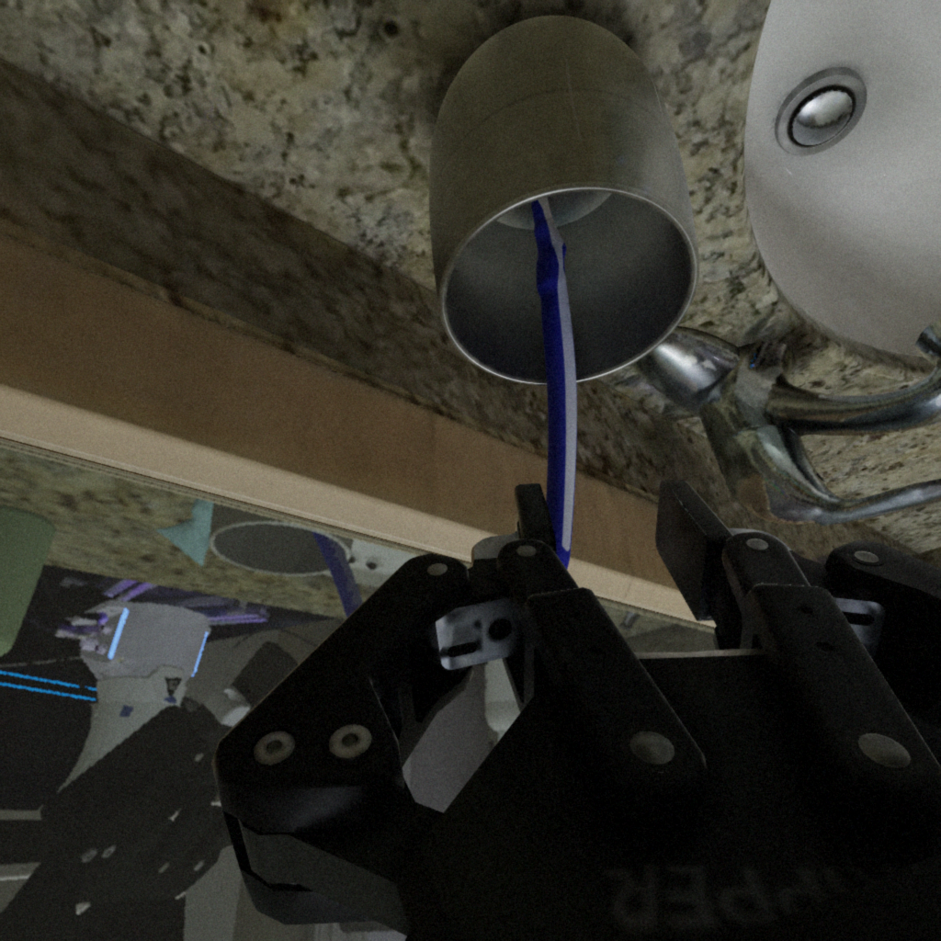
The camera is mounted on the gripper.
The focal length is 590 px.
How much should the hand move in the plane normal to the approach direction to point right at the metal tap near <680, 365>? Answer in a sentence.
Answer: The move is 8.4 centimetres right and 0.3 centimetres up.
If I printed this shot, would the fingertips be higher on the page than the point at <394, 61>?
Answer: No.
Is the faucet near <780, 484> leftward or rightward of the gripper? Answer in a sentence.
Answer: That's right.
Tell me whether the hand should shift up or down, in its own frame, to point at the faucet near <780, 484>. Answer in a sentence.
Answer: In the gripper's own frame, the vertical direction toward the faucet near <780, 484> is down.
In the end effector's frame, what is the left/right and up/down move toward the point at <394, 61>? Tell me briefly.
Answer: Roughly 6.7 centimetres left and 13.5 centimetres up.
